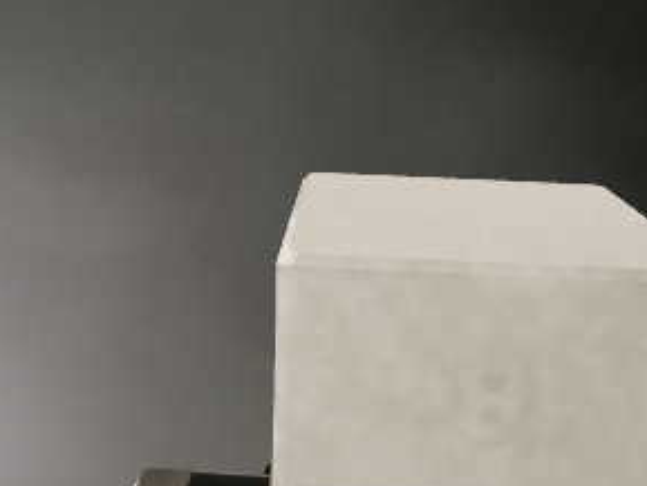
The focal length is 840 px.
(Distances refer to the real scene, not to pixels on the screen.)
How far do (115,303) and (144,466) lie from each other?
32 millimetres

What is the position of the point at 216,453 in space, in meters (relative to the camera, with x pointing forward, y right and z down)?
(0.154, -0.020, 0.039)

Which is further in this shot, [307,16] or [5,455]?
[5,455]

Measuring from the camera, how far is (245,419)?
15.2cm

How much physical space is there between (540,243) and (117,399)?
109 mm

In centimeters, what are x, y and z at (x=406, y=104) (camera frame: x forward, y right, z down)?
(13.5, 1.3, -2.2)

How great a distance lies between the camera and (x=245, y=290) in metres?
0.145

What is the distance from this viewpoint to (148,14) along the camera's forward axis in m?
0.133

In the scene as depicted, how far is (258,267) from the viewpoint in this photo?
143 mm

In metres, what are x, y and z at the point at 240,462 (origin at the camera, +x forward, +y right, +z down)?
(0.154, -0.015, 0.041)

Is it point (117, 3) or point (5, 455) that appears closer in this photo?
point (117, 3)

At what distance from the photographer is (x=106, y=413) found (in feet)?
0.500

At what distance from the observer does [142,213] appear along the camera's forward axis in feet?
0.465

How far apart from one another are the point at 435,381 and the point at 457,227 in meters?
0.013

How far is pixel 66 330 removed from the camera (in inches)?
5.84

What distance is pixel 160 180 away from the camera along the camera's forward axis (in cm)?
14.0

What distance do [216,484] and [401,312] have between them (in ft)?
0.107

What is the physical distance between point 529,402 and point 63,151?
103 mm

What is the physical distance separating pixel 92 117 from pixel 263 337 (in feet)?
0.151

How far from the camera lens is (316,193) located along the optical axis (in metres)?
0.074
